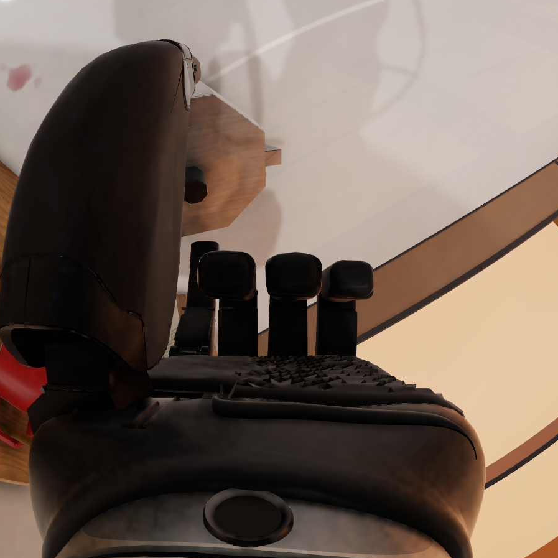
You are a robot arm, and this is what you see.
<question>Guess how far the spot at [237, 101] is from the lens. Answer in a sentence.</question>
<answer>From the lens, the spot at [237, 101] is about 7.5 in away.</answer>
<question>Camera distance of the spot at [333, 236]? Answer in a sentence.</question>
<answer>The estimated depth of the spot at [333, 236] from the camera is 12.4 in.</answer>
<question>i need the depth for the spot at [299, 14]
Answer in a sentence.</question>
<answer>The z-distance from the camera to the spot at [299, 14] is 6.1 in.</answer>
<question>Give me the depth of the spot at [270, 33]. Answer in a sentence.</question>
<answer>The spot at [270, 33] is at a depth of 6.3 in.</answer>
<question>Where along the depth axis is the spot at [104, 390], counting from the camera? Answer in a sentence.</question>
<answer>The spot at [104, 390] has a depth from the camera of 1.7 in.</answer>
